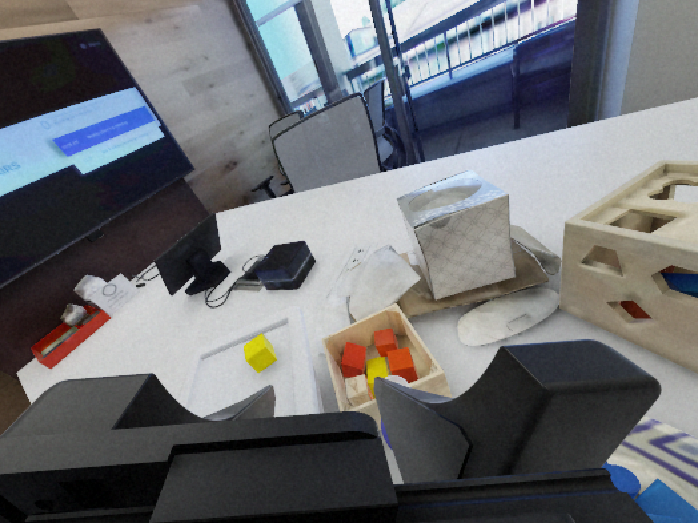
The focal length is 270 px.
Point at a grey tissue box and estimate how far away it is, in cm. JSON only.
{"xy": [472, 226], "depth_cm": 33.3}
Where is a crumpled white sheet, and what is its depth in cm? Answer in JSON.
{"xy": [369, 280], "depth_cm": 47.0}
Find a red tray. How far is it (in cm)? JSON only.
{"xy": [93, 325], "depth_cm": 107.4}
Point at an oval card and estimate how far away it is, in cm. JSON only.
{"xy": [490, 322], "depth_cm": 39.0}
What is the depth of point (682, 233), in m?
0.24
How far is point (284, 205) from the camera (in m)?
1.28
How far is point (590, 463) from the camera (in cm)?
5.3
